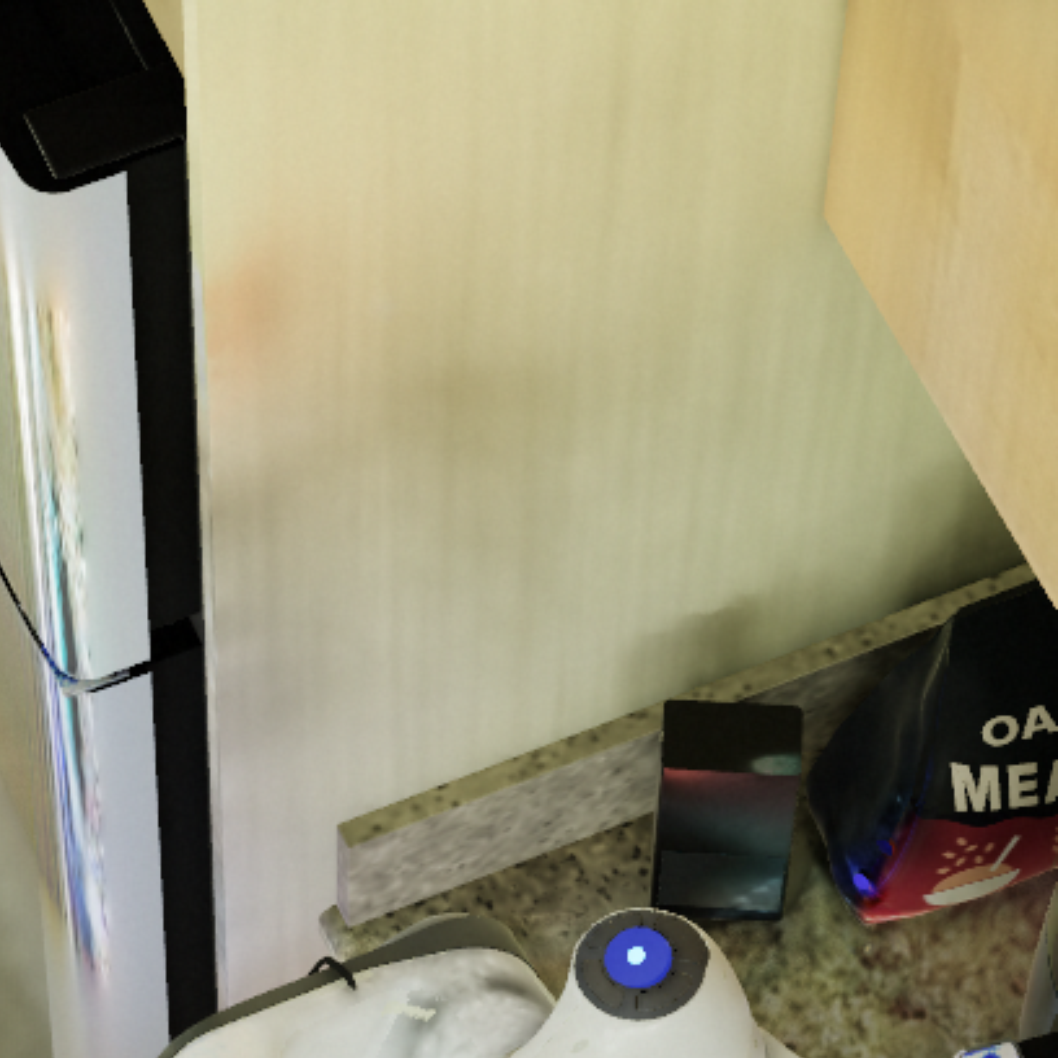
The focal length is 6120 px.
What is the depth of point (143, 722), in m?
3.684
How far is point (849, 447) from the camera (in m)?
3.708
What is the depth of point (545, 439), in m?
3.555
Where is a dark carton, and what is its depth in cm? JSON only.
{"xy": [722, 810], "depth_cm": 377.1}
